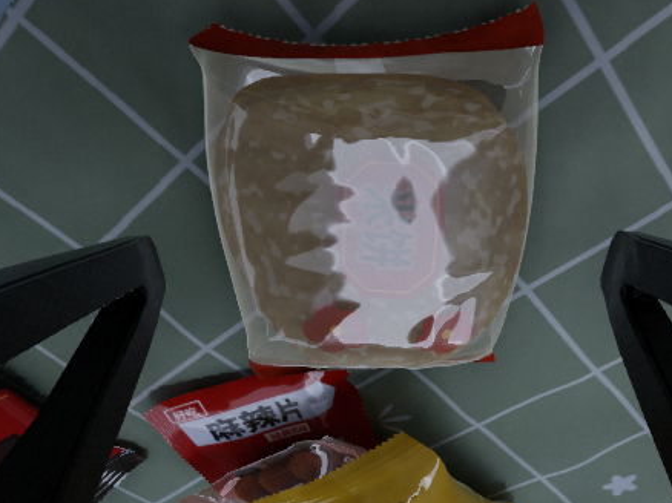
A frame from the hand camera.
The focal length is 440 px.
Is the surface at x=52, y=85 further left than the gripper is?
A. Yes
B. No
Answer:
A
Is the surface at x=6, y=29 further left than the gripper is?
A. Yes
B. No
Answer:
A
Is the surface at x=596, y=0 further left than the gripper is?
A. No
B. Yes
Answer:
A
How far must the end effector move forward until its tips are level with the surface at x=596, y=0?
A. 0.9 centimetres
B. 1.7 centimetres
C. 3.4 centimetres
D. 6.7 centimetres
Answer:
C
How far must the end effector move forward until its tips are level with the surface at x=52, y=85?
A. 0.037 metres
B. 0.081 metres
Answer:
A
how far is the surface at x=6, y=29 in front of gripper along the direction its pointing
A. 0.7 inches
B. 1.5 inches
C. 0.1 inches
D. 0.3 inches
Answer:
B
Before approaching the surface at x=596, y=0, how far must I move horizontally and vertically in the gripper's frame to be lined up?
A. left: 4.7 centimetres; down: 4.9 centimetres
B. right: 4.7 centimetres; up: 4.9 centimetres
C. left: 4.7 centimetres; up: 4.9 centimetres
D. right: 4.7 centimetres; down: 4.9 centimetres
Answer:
B
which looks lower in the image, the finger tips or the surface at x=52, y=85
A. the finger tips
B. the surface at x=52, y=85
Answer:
A
